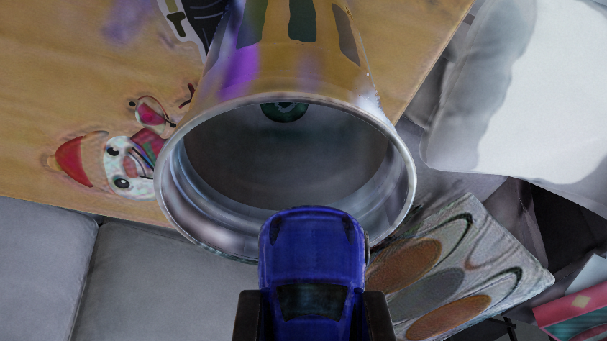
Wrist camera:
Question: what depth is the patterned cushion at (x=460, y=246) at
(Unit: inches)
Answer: 44.1in.

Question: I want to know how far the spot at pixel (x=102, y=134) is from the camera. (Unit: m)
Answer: 0.327m.

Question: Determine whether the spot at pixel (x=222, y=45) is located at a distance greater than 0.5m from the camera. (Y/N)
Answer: N.

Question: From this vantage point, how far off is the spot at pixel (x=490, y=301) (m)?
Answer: 1.143m.

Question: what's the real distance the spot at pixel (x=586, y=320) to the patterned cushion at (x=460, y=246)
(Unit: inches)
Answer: 17.6in.

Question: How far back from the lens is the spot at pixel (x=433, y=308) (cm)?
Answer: 118.5cm.

